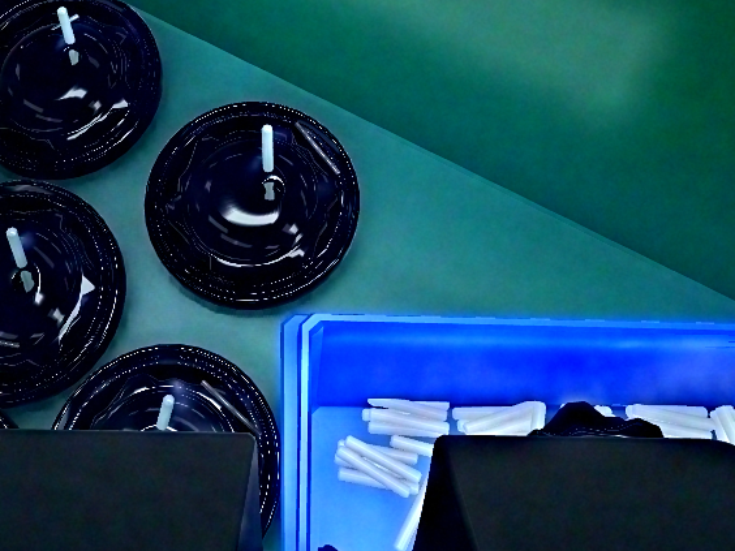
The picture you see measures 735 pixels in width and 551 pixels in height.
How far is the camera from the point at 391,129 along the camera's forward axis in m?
0.278

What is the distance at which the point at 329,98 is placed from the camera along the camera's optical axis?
28.0cm

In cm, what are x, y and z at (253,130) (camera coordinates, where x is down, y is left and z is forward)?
(-4.3, 3.4, 23.4)

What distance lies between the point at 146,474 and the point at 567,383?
0.492 ft

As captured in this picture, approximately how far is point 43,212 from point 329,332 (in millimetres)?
116

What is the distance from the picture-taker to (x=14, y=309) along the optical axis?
209mm

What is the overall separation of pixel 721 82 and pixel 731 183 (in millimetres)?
39

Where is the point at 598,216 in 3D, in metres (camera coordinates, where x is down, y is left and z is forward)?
(-0.020, -0.076, 0.274)

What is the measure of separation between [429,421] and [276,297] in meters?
0.053

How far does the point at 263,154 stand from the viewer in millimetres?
222

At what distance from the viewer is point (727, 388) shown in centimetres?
19.0

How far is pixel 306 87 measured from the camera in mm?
280

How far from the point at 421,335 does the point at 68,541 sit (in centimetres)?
11.0

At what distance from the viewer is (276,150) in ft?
0.752

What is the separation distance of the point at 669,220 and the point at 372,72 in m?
0.111

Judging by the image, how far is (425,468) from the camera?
20.0 cm

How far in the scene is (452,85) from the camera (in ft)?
0.934

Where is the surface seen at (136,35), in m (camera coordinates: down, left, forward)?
(-0.074, 0.072, 0.239)
